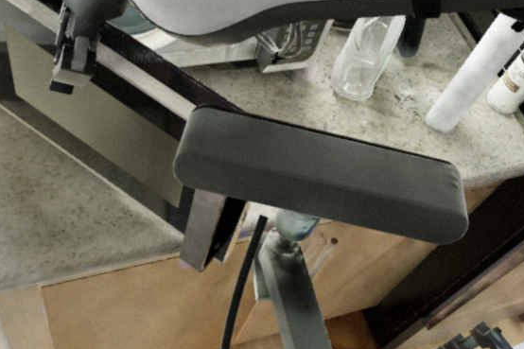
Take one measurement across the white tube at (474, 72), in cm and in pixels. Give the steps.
Real size ≈ 4.7 cm
Edges: (463, 63), (488, 84)
Size in the image = √((488 − 463)² + (84 − 63)²) = 33 px
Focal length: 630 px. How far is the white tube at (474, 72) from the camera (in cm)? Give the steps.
Depth = focal length × real size / size in the image = 630 × 4.7 / 33 = 89.7 cm
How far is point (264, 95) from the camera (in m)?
0.980
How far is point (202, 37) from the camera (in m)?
0.347
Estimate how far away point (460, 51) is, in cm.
111.5
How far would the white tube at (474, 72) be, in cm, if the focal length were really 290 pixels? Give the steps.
Depth = focal length × real size / size in the image = 290 × 4.7 / 33 = 41.3 cm
